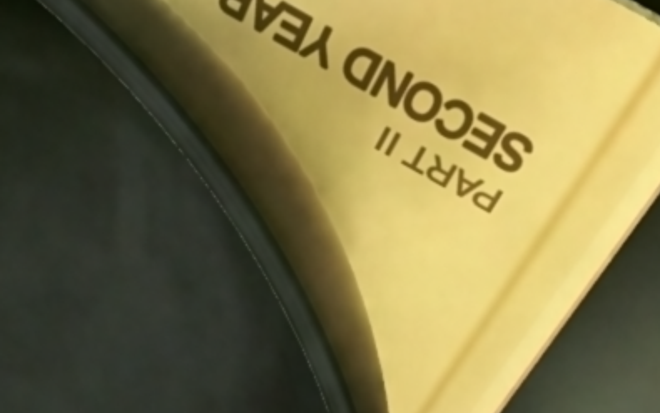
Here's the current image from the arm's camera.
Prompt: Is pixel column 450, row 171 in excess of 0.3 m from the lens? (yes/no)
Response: No.

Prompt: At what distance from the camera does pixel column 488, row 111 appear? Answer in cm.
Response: The depth is 14.0 cm.

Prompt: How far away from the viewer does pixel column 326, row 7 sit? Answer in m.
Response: Maybe 0.140 m.

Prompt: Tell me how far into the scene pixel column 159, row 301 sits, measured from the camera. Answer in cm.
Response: Close to 15.6 cm.

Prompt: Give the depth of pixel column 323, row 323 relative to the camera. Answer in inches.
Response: That's 3.1 in.

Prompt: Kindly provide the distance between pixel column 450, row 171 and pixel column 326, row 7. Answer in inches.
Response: Close to 1.3 in.

